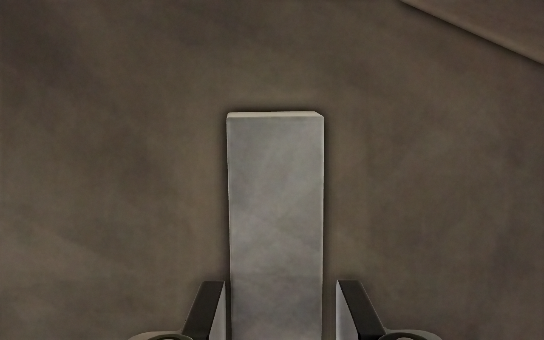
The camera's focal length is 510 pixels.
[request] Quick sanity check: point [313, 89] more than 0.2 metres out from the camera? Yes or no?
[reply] no
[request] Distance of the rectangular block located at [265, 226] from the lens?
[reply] Roughly 13.8 centimetres.
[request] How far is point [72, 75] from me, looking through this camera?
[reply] Estimated at 14.4 centimetres.
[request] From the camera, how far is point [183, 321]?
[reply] Its depth is about 16.4 centimetres.
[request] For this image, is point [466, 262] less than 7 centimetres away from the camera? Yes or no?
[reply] no
